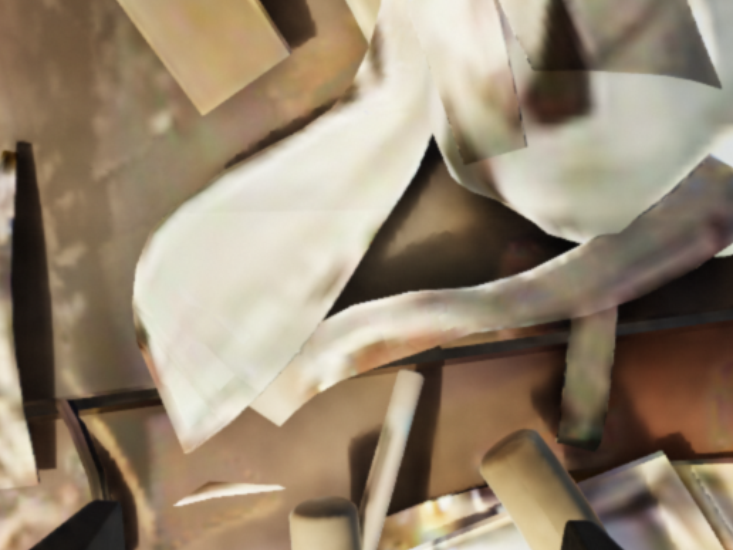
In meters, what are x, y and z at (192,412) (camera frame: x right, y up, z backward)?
(-0.031, -0.024, -0.176)

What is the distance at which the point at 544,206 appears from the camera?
163 millimetres

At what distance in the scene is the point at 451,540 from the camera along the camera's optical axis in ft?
0.60

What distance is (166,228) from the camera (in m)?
0.18

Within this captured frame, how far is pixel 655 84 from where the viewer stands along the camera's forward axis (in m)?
0.16

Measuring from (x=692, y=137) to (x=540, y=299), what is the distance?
36 millimetres

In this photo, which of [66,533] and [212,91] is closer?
[66,533]

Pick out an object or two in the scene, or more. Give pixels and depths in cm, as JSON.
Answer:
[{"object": "crumpled whitish strips", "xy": [664, 77], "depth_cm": 15.8}]

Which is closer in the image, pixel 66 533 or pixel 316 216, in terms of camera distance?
pixel 66 533

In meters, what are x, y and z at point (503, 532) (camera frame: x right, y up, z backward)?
(0.025, -0.047, -0.182)

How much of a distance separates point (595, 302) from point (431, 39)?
0.05 m

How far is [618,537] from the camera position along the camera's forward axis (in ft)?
0.59

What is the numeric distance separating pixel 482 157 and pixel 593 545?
77 mm

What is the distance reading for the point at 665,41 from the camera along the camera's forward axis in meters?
0.15

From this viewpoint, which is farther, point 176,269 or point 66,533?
point 176,269

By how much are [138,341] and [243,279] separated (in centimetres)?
3.2

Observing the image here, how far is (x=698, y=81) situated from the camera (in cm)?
15.7

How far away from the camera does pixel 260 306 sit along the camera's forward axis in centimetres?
17.2
